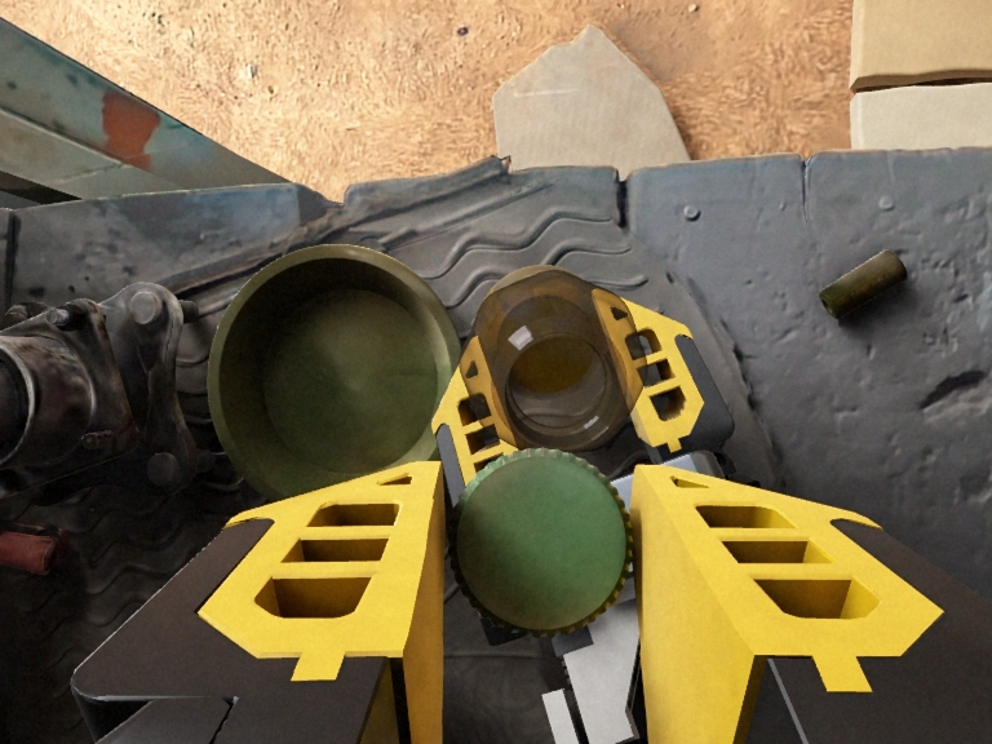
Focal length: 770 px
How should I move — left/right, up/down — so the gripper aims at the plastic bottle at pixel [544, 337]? 0.4 centimeters right, 0.6 centimeters up
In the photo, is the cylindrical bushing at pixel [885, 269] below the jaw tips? No
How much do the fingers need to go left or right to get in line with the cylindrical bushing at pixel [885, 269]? 16.2 centimeters right
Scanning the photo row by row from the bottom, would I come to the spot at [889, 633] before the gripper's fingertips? Yes
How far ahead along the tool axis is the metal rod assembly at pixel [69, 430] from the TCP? About 18.7 centimeters
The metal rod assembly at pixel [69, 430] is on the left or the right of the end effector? Left
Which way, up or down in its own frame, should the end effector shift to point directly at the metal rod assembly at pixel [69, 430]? Down
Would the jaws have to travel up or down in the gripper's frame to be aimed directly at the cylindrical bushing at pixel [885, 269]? Down
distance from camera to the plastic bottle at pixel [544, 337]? About 16.7 centimeters
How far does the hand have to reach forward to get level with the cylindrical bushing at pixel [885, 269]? About 21.0 centimeters
